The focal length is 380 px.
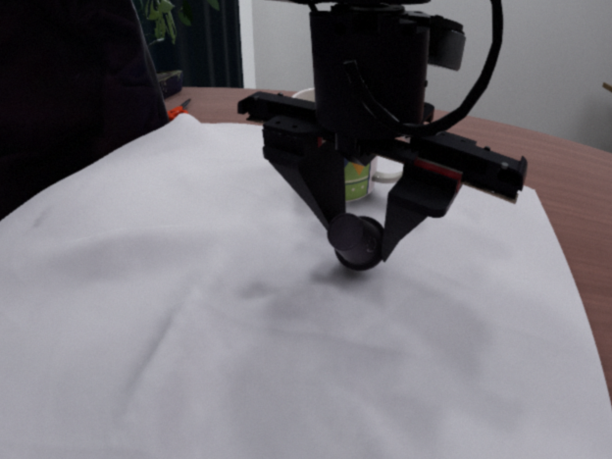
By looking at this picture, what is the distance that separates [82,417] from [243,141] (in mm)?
366

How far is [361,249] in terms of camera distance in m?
0.23

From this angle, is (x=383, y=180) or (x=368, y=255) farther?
(x=383, y=180)

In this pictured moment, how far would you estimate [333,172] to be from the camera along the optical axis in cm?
24.0

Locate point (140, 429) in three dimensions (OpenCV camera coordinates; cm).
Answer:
(-7.5, 9.1, 14.7)

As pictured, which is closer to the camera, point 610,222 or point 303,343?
point 303,343

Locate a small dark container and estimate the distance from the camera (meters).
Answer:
[346,239], 0.227 meters

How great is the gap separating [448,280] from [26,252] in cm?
32.6

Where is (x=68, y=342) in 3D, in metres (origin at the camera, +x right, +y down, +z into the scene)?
(-0.150, 0.070, 0.201)

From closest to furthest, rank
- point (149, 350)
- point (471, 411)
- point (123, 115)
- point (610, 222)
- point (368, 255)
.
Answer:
1. point (471, 411)
2. point (149, 350)
3. point (368, 255)
4. point (610, 222)
5. point (123, 115)

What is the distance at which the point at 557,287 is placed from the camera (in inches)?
9.75

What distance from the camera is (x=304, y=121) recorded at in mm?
214

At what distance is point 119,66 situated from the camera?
444 mm

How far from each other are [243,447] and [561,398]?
17.8 cm

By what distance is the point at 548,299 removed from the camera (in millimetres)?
238

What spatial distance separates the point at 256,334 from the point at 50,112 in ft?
1.20

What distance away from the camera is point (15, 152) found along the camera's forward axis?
331 mm

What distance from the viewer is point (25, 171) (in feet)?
1.15
